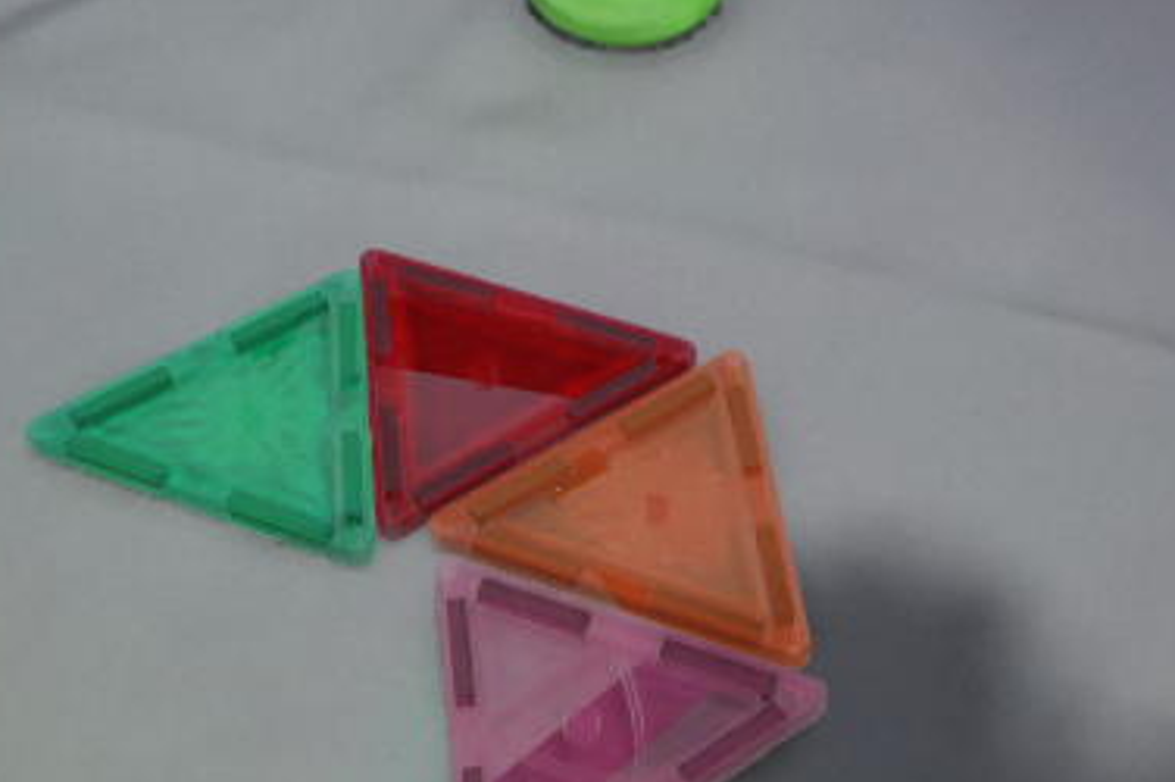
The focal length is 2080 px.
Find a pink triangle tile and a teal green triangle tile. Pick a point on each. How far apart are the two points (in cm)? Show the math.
Pink triangle tile: pixel (557, 739), depth ≈ 34.2 cm
Teal green triangle tile: pixel (276, 433), depth ≈ 38.8 cm
Difference across the image ≈ 7.3 cm
Depth difference = 38.8 - 34.2 = 4.6 cm
Distance = √(difference across the image² + depth difference²) = √(7.3² + 4.6²) = 8.6 cm
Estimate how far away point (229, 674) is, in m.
0.357
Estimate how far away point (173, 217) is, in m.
0.436
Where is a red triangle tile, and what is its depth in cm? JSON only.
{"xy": [467, 348], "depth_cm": 40.3}
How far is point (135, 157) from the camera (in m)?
0.449
